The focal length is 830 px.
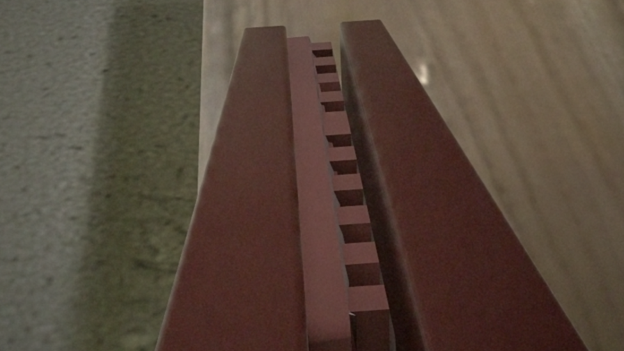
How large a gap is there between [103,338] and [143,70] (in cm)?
59.2

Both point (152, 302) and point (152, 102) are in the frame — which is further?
point (152, 102)

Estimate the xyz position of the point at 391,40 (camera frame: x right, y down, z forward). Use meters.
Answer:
(0.007, -0.011, 0.071)

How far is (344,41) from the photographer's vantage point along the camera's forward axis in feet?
0.237

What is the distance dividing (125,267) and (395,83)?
4.128ft

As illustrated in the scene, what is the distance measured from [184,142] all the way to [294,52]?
140.6 centimetres

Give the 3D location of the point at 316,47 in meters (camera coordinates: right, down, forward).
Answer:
(0.000, -0.011, 0.074)

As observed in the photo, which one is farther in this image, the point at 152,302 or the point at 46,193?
the point at 46,193

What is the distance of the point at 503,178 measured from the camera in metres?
0.203

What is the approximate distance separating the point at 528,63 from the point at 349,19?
0.054 meters

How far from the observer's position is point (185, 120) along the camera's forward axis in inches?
58.96

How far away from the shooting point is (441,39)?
0.791 ft

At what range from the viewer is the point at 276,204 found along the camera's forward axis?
0.152 ft

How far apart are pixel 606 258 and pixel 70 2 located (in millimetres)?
1717

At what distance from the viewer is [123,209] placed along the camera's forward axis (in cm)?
135.6

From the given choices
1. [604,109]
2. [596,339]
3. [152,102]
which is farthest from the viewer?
[152,102]

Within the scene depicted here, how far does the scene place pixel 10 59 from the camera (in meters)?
1.632

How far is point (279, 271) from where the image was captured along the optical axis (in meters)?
0.040

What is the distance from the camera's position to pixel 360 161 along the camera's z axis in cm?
6.3

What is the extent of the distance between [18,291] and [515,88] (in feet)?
3.795

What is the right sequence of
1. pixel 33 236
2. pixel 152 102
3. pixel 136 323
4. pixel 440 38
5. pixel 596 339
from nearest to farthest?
1. pixel 596 339
2. pixel 440 38
3. pixel 136 323
4. pixel 33 236
5. pixel 152 102

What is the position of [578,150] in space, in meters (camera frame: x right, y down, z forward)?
(0.067, -0.006, 0.209)

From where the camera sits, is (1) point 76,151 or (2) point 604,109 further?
(1) point 76,151
